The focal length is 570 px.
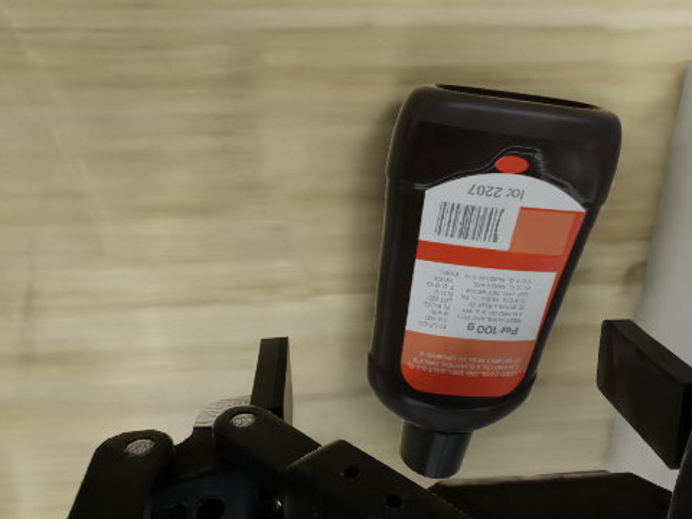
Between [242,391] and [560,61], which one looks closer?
[560,61]

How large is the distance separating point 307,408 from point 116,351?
0.087m

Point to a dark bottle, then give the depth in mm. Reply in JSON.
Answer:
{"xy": [441, 339], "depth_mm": 215}

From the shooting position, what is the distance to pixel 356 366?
255mm

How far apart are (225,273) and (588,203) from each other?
0.456 ft

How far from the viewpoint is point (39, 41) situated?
0.632ft

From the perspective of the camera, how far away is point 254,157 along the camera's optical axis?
0.214 m

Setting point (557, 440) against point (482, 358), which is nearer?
point (482, 358)

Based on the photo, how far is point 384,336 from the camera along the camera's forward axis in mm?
220

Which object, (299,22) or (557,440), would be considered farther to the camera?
(557,440)

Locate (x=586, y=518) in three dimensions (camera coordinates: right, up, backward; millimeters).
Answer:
(36, -39, -86)

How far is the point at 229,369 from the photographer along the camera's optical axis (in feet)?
0.823

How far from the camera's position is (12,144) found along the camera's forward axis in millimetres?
206

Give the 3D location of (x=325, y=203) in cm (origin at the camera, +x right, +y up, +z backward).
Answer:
(-0.8, 2.2, -22.3)

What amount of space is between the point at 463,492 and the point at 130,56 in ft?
0.577

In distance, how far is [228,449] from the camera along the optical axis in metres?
0.103

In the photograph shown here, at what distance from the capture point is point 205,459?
108 mm

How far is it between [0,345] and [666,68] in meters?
0.283
